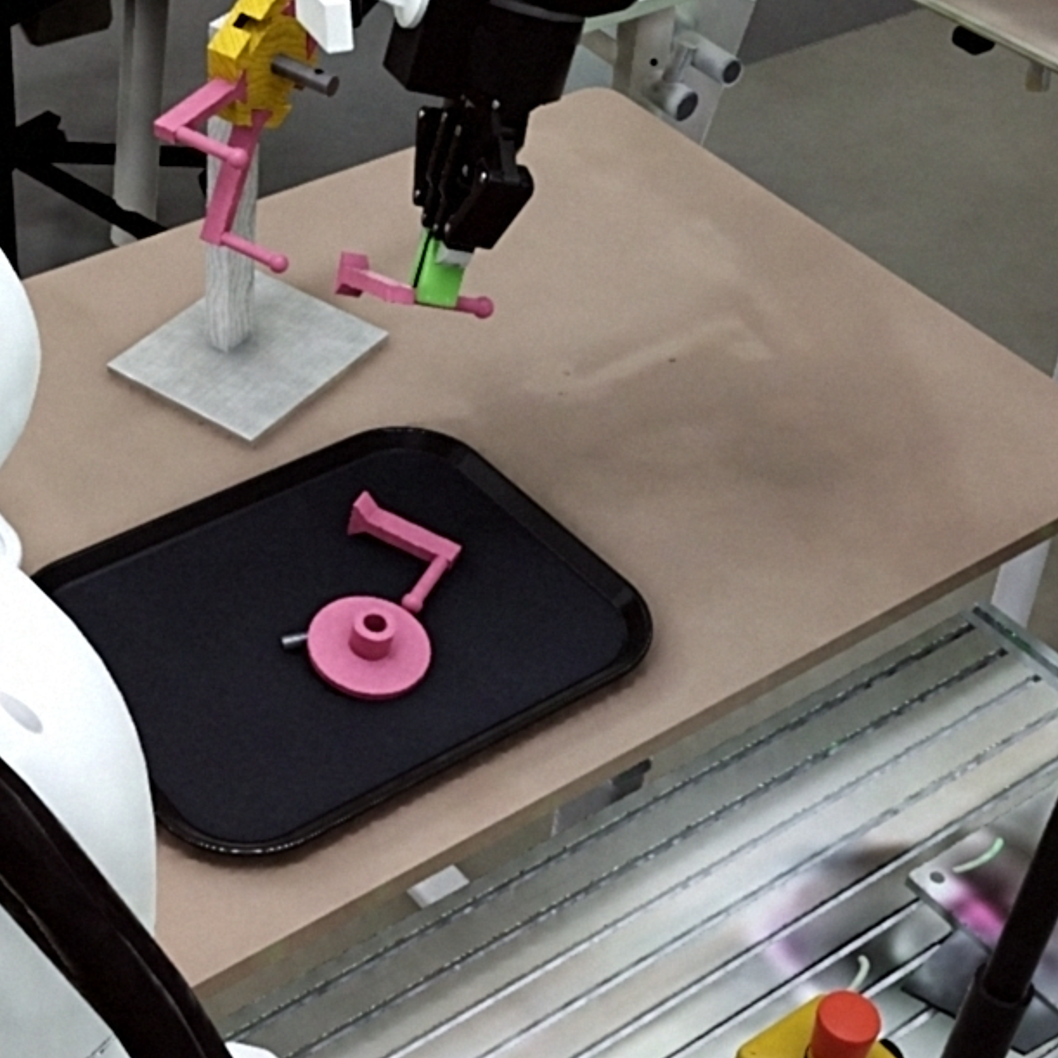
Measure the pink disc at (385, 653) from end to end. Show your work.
Real size ≈ 7.4 cm
Opposite edges: (309, 628), (427, 667)
Apparent size = √((427 - 309)² + (667 - 628)²) = 124 px
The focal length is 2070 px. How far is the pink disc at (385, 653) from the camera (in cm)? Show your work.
Distance from the camera = focal length · real size / apparent size = 2070 · 7.4 / 124 = 123.5 cm
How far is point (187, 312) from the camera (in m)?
1.498
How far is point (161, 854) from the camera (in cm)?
112.8
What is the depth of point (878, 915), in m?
1.278
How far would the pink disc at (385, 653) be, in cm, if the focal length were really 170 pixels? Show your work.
Distance from the camera = focal length · real size / apparent size = 170 · 7.4 / 124 = 10.1 cm
